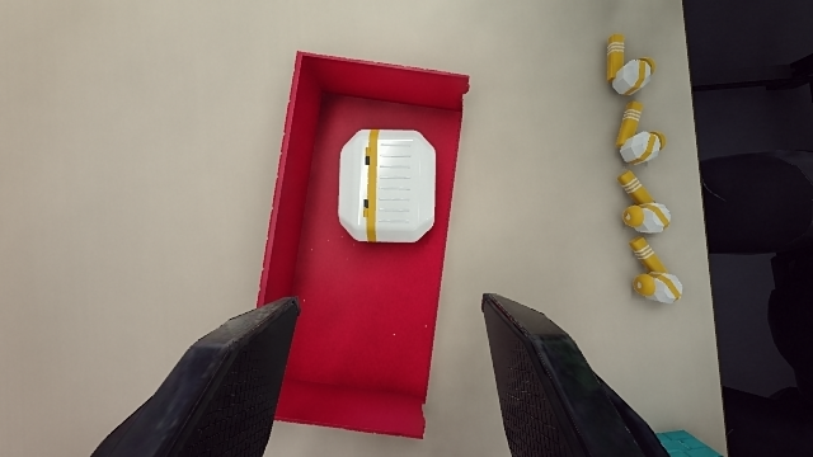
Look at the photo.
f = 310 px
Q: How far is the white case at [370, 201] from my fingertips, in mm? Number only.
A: 58
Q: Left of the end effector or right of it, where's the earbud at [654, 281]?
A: right
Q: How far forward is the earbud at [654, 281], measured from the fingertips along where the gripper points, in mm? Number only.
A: 50
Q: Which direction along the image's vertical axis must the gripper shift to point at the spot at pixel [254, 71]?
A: up
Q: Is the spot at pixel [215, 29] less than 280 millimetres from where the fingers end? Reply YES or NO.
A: YES
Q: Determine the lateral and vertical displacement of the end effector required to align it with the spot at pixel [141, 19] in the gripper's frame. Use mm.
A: 133 left; 78 up
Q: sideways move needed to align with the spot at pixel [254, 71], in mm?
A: 75 left
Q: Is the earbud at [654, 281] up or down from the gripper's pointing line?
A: down
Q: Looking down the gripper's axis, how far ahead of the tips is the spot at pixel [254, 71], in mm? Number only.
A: 112
